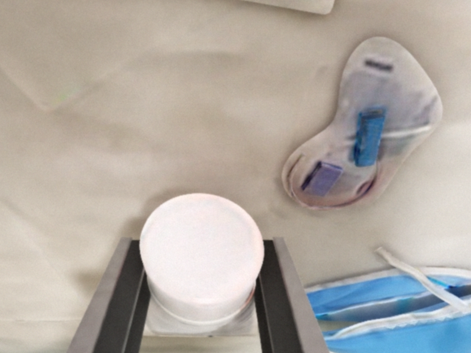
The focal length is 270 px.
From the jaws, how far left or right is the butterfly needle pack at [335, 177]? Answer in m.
right: 0.073
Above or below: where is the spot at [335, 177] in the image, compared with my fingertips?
above
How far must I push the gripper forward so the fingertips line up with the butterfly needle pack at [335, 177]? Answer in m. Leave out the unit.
0.045
